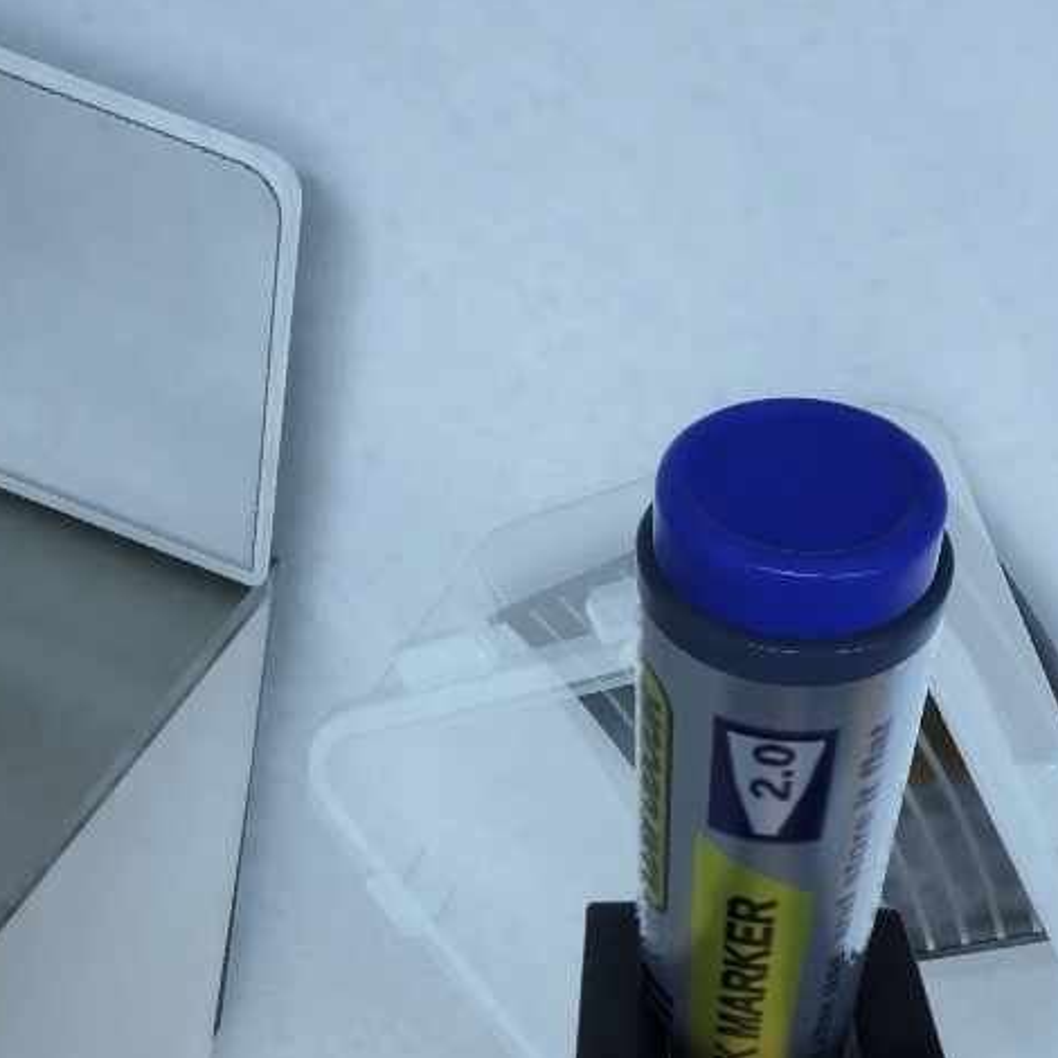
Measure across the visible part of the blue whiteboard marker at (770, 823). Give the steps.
Physical size ≈ 1.8 cm
Endpoints: (635, 823), (895, 823)
Size in pixels = 895 - 635 = 260 px
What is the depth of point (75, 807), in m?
0.235
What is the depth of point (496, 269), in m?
0.246
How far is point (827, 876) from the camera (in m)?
0.084
